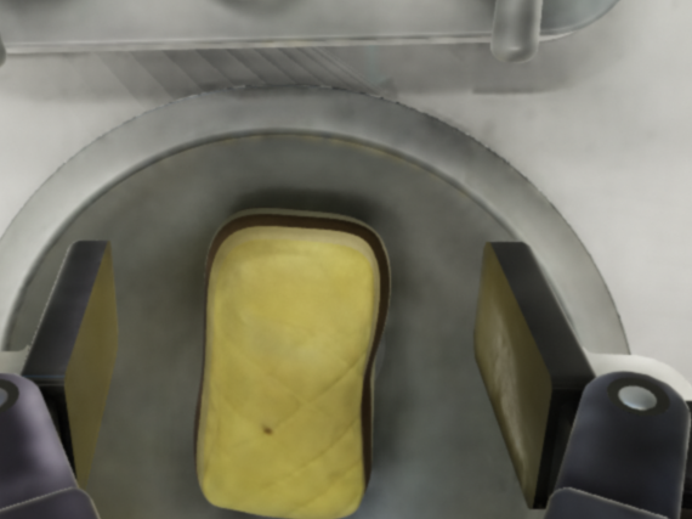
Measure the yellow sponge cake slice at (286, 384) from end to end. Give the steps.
Actual span ~ 8.5 cm
Endpoints: (272, 517), (305, 209)
Apparent span = sqrt((305 - 272)**2 + (517 - 209)**2) = 310 px
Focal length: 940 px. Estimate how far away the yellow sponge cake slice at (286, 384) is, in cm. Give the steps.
Distance = focal length * actual span / apparent span = 940 * 8.5 / 310 = 25.8 cm
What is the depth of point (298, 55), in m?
0.216
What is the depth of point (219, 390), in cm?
25.0
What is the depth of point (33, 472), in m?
0.099
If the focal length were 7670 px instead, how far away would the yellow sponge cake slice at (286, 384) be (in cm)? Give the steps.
Distance = focal length * actual span / apparent span = 7670 * 8.5 / 310 = 210.3 cm
